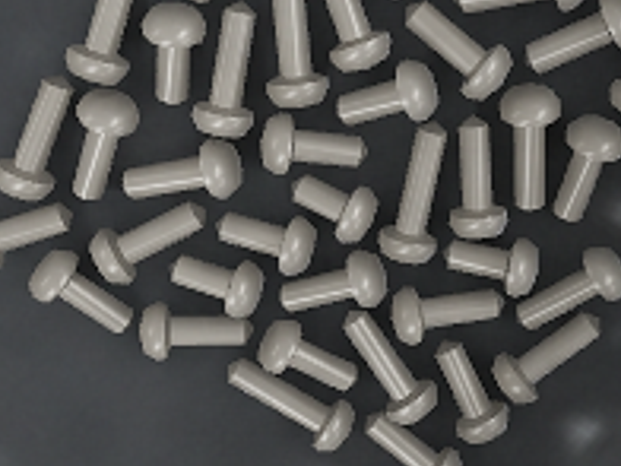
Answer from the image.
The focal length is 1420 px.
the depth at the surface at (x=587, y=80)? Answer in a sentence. The estimated depth of the surface at (x=587, y=80) from the camera is 10.8 centimetres.
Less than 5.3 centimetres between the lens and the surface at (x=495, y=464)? No.
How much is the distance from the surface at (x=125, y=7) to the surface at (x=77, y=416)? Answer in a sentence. The direct distance between the surface at (x=125, y=7) and the surface at (x=77, y=416) works out to 3.8 centimetres.
